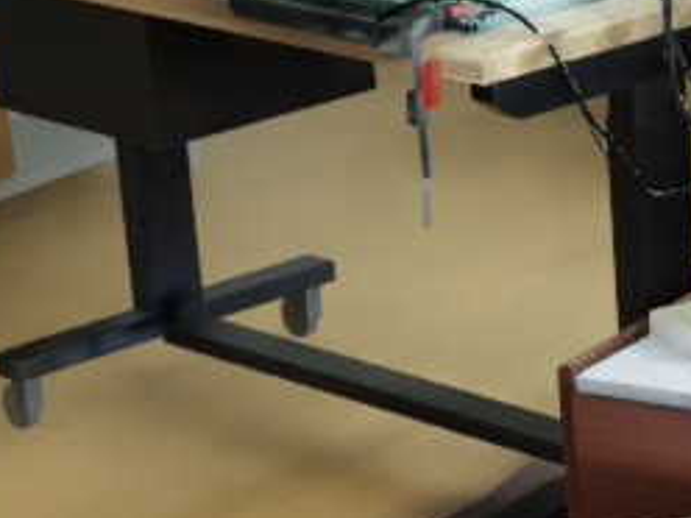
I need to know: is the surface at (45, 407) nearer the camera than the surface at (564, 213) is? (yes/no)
Yes.
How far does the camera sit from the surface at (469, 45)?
The depth is 3.53 meters.
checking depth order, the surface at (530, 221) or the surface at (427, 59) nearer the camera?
The surface at (427, 59), it seems.
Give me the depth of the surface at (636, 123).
3.69 meters, roughly.
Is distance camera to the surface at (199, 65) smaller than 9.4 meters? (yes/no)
Yes.
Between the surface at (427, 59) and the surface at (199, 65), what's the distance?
About 0.74 meters apart.
